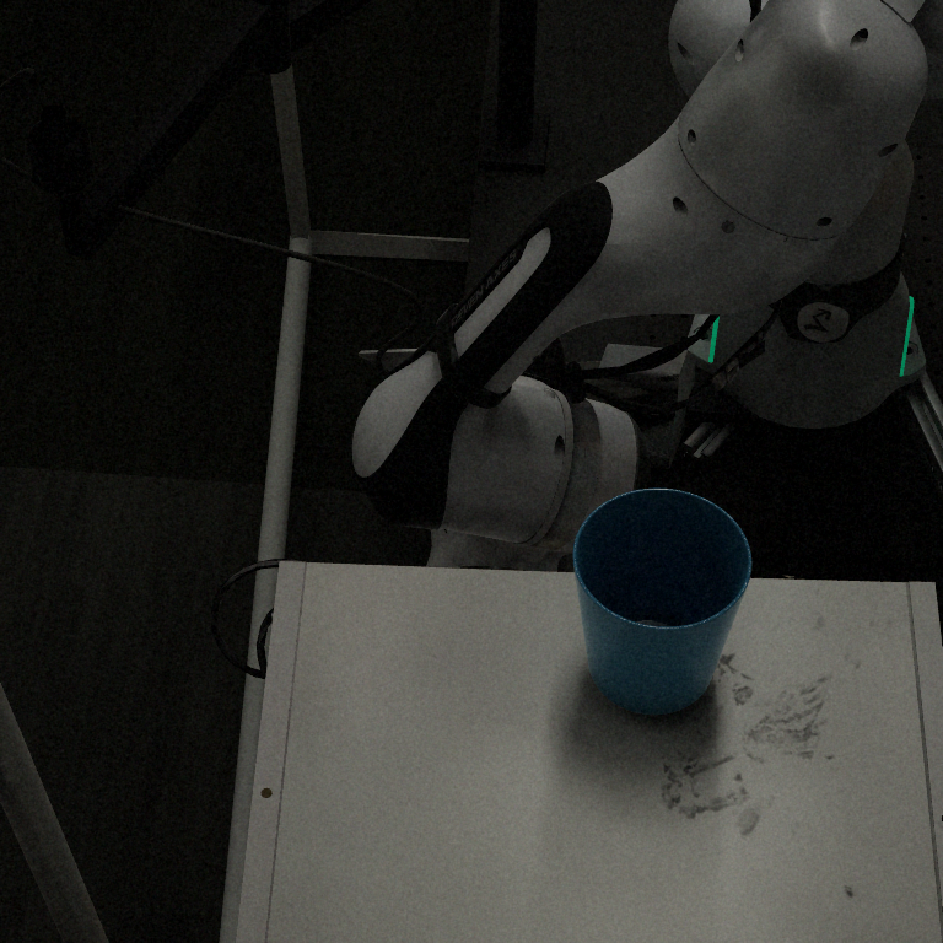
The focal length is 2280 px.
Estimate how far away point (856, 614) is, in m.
1.071
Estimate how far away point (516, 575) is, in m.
1.085
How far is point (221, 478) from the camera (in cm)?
293.9
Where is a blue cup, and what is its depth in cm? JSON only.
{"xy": [685, 571], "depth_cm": 103.9}
